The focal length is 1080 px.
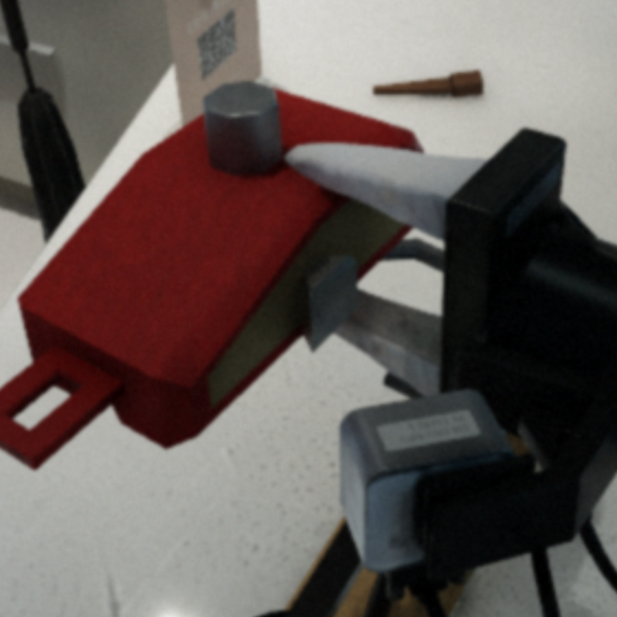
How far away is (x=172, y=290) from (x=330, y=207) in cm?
6.2

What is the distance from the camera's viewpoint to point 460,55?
36.52 inches

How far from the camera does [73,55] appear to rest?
4.979 feet

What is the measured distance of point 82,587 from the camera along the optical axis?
0.66m

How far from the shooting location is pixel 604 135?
0.87m

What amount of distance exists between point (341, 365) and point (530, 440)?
0.43 m

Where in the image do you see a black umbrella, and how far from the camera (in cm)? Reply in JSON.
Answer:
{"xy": [55, 185], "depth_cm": 148.4}

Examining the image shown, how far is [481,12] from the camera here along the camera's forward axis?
96.1 centimetres

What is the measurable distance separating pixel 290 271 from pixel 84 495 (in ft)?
1.24

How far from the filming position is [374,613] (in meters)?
0.59

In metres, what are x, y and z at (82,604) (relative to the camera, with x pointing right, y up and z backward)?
(-0.134, -0.174, -0.651)

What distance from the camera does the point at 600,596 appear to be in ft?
2.15

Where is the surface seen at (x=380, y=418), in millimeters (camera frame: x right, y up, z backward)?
(19, -29, -295)

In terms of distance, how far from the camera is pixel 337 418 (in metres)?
0.72
